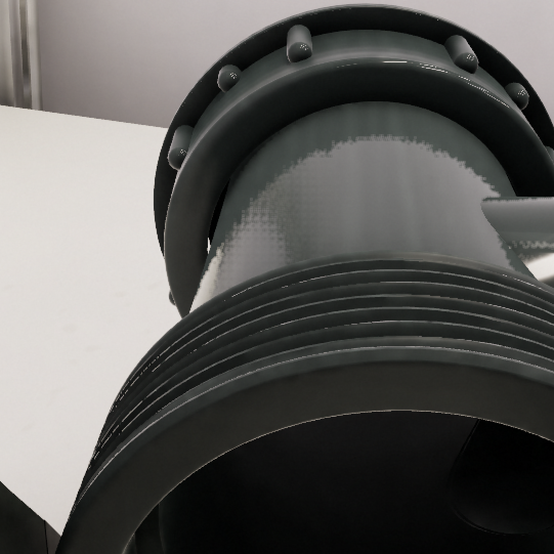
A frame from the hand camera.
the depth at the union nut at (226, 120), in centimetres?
Approximately 13.6 cm.
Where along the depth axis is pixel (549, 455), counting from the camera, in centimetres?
Approximately 12.8 cm.
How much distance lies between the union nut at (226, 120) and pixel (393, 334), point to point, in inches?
Approximately 3.0 in.
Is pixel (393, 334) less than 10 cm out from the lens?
Yes.
